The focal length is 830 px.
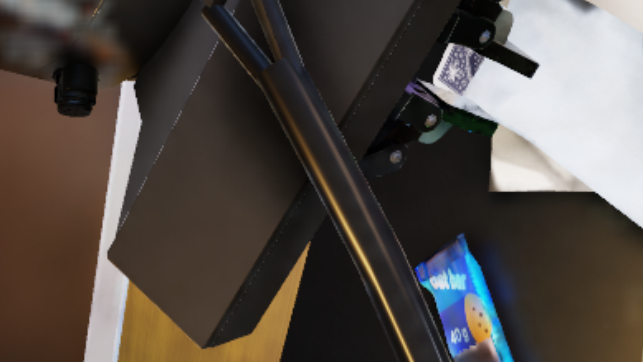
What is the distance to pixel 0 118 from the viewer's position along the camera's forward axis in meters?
2.01

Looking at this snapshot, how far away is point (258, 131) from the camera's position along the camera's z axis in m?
0.18

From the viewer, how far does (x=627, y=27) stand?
0.42 metres

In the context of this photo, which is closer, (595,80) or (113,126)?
(595,80)

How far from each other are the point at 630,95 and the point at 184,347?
6.317 feet

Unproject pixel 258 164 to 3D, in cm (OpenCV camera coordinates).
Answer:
(-1.3, -0.3, 17.7)

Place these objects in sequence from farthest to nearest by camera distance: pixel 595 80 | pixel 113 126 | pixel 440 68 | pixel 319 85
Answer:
pixel 113 126 > pixel 440 68 > pixel 595 80 > pixel 319 85

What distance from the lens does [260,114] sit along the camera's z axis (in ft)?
0.58

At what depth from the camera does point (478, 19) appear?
0.30 metres

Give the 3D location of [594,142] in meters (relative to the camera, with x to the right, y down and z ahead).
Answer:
(0.148, -0.020, 0.450)

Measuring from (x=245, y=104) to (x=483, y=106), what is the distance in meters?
0.33

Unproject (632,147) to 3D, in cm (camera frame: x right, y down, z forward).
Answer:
(16.3, -1.7, 43.4)

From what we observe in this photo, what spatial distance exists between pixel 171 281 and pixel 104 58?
0.06 m

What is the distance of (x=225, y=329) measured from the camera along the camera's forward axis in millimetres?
188

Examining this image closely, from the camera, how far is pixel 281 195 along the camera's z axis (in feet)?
0.57

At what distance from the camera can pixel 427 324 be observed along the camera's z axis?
15.6cm

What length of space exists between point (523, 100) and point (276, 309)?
4.859ft

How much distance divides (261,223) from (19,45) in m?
0.07

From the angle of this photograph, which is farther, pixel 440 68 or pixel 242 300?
pixel 440 68

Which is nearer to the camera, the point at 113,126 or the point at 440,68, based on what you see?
the point at 440,68

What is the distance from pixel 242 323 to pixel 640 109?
302mm

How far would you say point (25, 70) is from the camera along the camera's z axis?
0.21 meters

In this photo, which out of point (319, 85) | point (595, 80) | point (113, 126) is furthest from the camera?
point (113, 126)
